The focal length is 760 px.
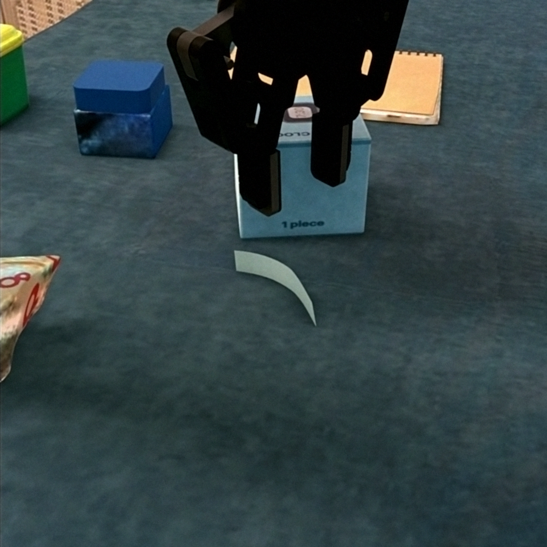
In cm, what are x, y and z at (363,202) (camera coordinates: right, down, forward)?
(5.8, -4.6, 48.9)

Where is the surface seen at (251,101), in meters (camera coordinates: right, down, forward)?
(-0.011, -0.086, 0.376)

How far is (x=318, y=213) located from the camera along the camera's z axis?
49.1 centimetres

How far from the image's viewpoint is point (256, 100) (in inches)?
14.30

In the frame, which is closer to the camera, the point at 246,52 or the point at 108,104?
the point at 246,52

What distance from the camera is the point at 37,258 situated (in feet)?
1.335

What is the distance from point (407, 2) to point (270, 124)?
10.1cm

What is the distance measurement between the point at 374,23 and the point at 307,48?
0.062 metres

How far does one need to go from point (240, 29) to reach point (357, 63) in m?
0.073

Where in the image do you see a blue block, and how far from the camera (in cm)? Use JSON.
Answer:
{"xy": [105, 98], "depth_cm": 56.6}

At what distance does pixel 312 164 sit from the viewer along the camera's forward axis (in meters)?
0.431

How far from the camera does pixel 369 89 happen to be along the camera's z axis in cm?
40.2

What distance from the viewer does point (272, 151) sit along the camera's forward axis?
374 millimetres

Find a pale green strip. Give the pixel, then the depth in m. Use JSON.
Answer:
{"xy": [243, 265], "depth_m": 0.465}

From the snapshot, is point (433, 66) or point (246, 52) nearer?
point (246, 52)

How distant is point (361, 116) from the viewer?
488mm

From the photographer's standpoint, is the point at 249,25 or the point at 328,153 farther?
the point at 328,153

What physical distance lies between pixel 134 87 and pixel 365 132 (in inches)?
7.62

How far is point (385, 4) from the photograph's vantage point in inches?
15.25
